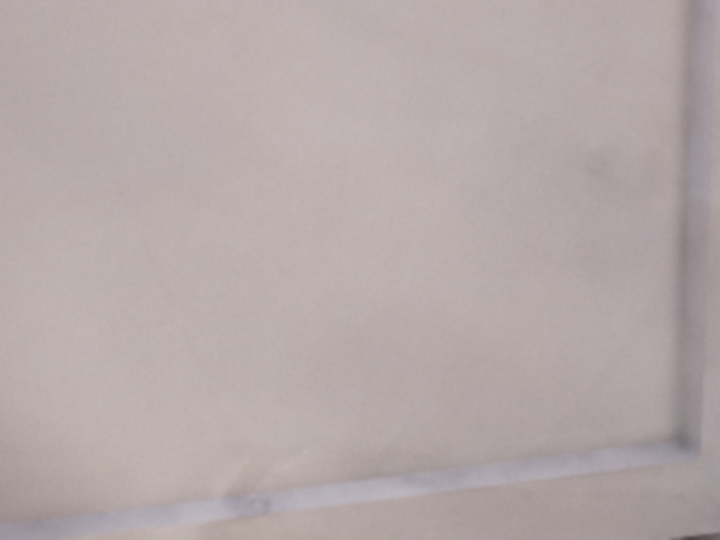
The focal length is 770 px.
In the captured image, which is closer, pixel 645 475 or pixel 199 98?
pixel 199 98

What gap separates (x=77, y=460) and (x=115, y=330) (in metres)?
0.034

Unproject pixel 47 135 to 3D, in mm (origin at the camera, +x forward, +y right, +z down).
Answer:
(152, -61, -26)

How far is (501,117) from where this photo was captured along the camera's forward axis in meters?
0.155

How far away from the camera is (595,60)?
152 millimetres

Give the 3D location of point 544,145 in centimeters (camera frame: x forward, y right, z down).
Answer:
(15.7, 3.7, -2.5)

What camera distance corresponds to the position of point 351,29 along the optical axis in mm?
148

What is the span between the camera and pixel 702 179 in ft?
0.518

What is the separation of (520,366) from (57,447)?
0.106 metres

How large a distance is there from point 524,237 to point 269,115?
0.059 meters

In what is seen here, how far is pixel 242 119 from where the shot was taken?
0.500 ft

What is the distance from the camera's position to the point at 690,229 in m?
0.164

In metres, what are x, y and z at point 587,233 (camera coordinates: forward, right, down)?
(0.164, 0.048, -0.008)

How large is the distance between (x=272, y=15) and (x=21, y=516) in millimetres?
127

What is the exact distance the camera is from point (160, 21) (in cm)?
14.6

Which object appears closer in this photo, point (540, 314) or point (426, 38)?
point (426, 38)

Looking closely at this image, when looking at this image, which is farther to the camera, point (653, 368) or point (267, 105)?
point (653, 368)

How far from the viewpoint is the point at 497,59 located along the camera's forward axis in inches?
5.94

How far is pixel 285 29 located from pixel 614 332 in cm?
9.6

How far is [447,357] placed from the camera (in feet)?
0.564

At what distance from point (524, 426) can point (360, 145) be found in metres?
0.076
